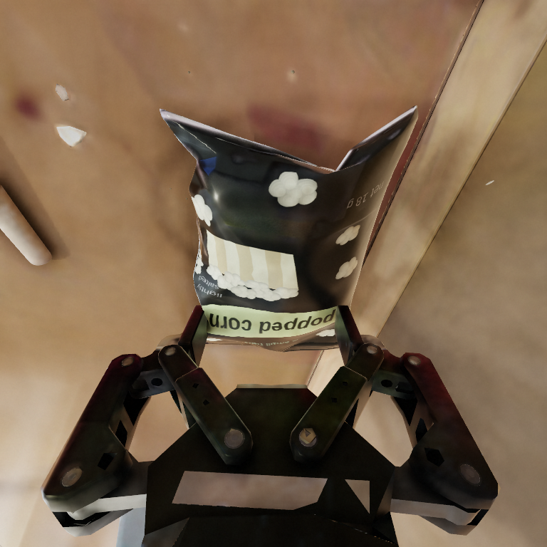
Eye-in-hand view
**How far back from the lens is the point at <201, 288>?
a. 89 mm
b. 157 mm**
b

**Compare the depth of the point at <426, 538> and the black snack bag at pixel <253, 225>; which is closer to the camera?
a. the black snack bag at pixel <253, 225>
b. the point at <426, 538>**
a

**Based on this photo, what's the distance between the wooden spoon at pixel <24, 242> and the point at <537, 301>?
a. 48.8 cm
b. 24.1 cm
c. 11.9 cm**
b

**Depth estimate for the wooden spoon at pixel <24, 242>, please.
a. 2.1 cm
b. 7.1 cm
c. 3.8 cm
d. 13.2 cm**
d

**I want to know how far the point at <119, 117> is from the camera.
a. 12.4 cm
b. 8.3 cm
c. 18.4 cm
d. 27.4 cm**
a

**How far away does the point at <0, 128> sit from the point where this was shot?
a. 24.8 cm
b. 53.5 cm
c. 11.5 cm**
c

